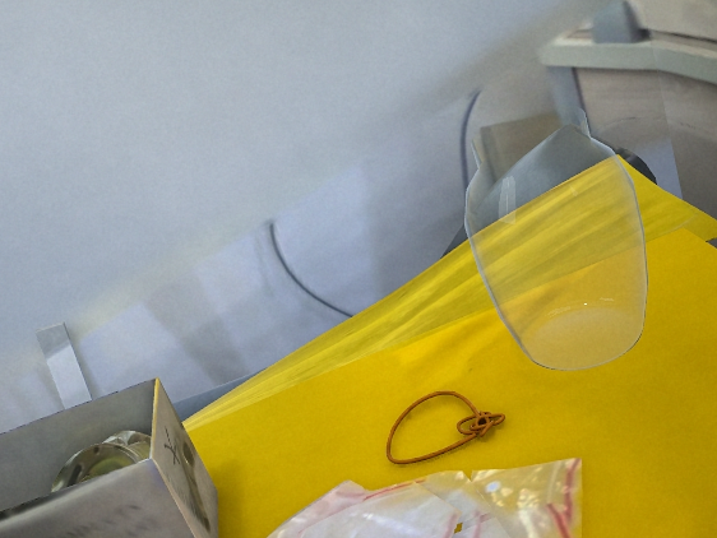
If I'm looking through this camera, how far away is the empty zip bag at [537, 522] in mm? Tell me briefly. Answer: Roughly 544 mm.
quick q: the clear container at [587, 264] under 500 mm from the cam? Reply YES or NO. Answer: NO
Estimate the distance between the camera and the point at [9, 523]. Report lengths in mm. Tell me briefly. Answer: About 554 mm.
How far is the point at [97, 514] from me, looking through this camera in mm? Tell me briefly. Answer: I'd estimate 560 mm.
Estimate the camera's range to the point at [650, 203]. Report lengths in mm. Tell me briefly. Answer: About 904 mm.
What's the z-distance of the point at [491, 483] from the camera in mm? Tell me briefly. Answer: About 586 mm.
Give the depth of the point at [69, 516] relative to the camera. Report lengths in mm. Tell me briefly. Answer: Approximately 558 mm.
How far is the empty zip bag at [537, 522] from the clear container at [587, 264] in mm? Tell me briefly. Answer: Roughly 170 mm in a straight line.
